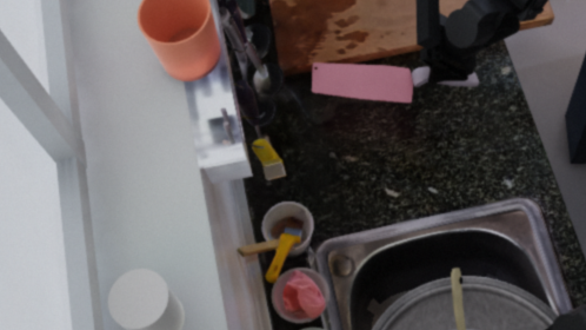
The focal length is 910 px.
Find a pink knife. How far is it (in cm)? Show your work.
Position in the image: (374, 76)
Edges: (311, 79), (421, 85)
Span in pixels = √((421 − 311)² + (85 − 79)²) = 110 px
True span ≈ 18.7 cm
Distance = focal length × true span ÷ span in pixels = 910 × 18.7 ÷ 110 = 154.7 cm
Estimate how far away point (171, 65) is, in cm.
118.8
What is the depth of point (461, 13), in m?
1.330
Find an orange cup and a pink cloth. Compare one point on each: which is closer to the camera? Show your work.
Orange cup: at (175, 46), depth ≈ 113.5 cm
Pink cloth: at (307, 296), depth ≈ 141.8 cm
Compare the depths: 113.5 < 141.8
Answer: orange cup
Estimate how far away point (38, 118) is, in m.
1.055
